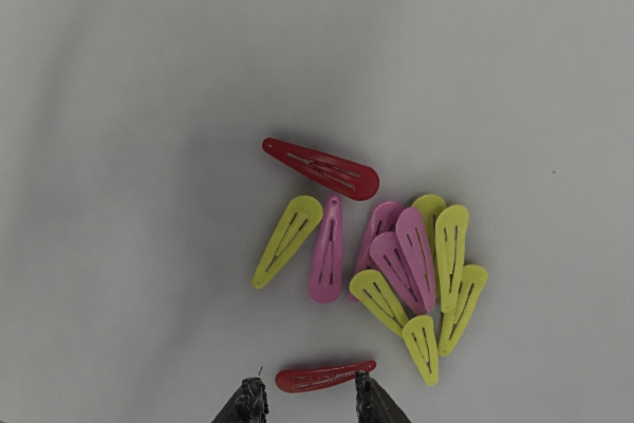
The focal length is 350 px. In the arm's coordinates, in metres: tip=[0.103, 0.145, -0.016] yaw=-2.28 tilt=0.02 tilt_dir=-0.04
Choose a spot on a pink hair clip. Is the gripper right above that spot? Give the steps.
Pink hair clip: pixel (334, 214)
Spot straight below the gripper: (309, 292)
Error right in the image ≈ 0.010 m
Error up in the image ≈ 0.033 m
Image right, in the arm's axes = (cos(yaw), sin(yaw)) = (cos(-2.28), sin(-2.28)) = (-0.651, -0.759)
Image up, in the arm's axes = (-sin(yaw), cos(yaw)) = (0.759, -0.651)
Move = error right × image right + error up × image up = 0.010 × (-0.651, -0.759) + 0.033 × (0.759, -0.651) = (0.019, -0.029) m
Goal = tip + move = (0.103, 0.145) + (0.019, -0.029) = (0.122, 0.116) m
Distance to move = √(0.019² + (-0.029)²) = 0.035 m
Lined up (within 0.02 m)? 0.035 ≥ 0.02, so no
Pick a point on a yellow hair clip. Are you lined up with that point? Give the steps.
Yellow hair clip: pixel (452, 220)
Spot straight below the gripper: (309, 292)
Error right in the image ≈ 0.051 m
Error up in the image ≈ 0.031 m
Image right, in the arm's axes = (cos(yaw), sin(yaw)) = (cos(-2.28), sin(-2.28)) = (-0.651, -0.759)
Image up, in the arm's axes = (-sin(yaw), cos(yaw)) = (0.759, -0.651)
Move = error right × image right + error up × image up = 0.051 × (-0.651, -0.759) + 0.031 × (0.759, -0.651) = (-0.010, -0.059) m
Goal = tip + move = (0.103, 0.145) + (-0.010, -0.059) = (0.093, 0.086) m
Distance to move = √((-0.010)² + (-0.059)²) = 0.060 m
Lined up (within 0.02 m)? 0.060 ≥ 0.02, so no
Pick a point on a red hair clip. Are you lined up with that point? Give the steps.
Red hair clip: pixel (371, 177)
Spot straight below the gripper: (309, 292)
Error right in the image ≈ 0.023 m
Error up in the image ≈ 0.046 m
Image right, in the arm's axes = (cos(yaw), sin(yaw)) = (cos(-2.28), sin(-2.28)) = (-0.651, -0.759)
Image up, in the arm's axes = (-sin(yaw), cos(yaw)) = (0.759, -0.651)
Move = error right × image right + error up × image up = 0.023 × (-0.651, -0.759) + 0.046 × (0.759, -0.651) = (0.020, -0.047) m
Goal = tip + move = (0.103, 0.145) + (0.020, -0.047) = (0.123, 0.098) m
Distance to move = √(0.020² + (-0.047)²) = 0.051 m
Lined up (within 0.02 m)? 0.051 ≥ 0.02, so no
